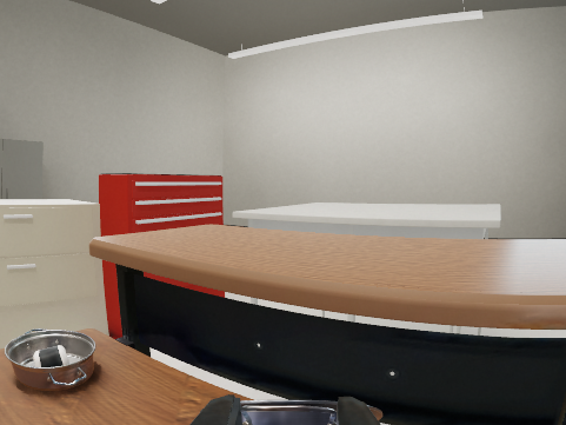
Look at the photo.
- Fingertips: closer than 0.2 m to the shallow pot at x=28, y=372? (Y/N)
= N.
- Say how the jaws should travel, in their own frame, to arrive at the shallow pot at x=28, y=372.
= 0.248 m to the left, 0.092 m down, 0.137 m forward.
